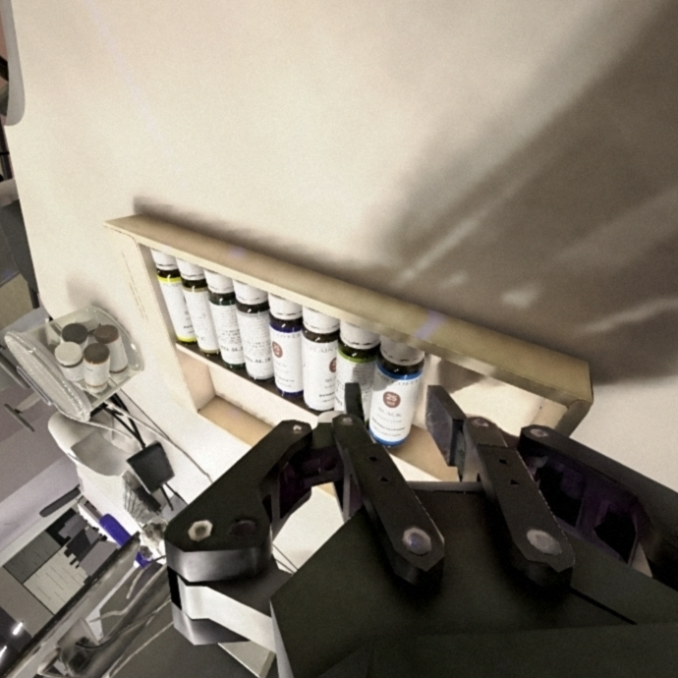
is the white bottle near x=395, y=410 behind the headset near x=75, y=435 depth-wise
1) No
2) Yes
1
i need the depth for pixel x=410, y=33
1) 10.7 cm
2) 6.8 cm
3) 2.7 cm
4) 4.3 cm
1
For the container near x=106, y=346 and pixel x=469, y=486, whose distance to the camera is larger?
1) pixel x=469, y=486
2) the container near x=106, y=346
2
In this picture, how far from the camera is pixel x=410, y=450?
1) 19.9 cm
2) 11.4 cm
1
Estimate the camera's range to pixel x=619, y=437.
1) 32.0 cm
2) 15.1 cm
2
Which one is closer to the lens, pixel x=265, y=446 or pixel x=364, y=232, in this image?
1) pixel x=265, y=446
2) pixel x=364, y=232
1
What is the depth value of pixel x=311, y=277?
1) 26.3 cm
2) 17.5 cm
2
